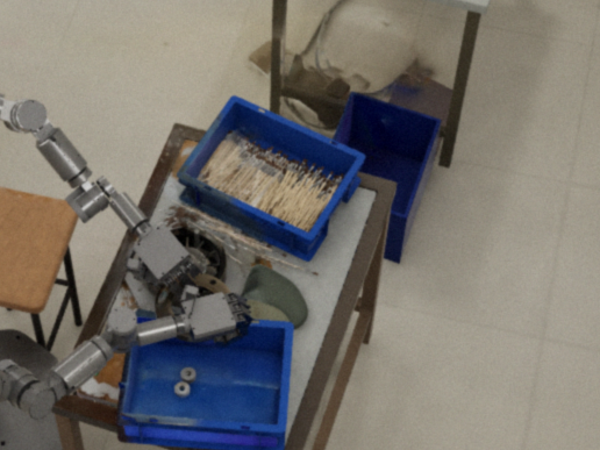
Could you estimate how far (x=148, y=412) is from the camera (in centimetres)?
361.2

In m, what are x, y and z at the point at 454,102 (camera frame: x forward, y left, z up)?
(4.772, -0.478, 0.380)

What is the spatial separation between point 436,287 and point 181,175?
3.977ft

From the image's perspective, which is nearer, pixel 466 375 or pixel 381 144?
pixel 466 375

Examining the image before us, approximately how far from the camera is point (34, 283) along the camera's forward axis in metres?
4.025

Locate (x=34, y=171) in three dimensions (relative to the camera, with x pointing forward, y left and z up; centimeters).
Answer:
(498.7, 88.3, 17.9)

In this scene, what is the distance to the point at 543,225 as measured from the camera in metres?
4.937

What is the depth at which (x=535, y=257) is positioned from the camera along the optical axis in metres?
4.867

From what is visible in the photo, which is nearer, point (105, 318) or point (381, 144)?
point (105, 318)

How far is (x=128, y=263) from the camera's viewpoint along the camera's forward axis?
11.569 feet

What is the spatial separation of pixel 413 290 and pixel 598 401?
655 millimetres

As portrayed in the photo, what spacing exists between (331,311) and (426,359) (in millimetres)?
909

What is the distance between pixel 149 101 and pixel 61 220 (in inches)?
43.79

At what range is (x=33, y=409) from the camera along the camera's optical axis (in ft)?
10.565

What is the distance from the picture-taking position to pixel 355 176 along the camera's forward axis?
3.930m

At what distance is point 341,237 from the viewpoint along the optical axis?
393.5 cm

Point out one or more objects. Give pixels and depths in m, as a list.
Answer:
- blue crate (218, 206): 3.928 m
- stool (2, 250): 4.075 m
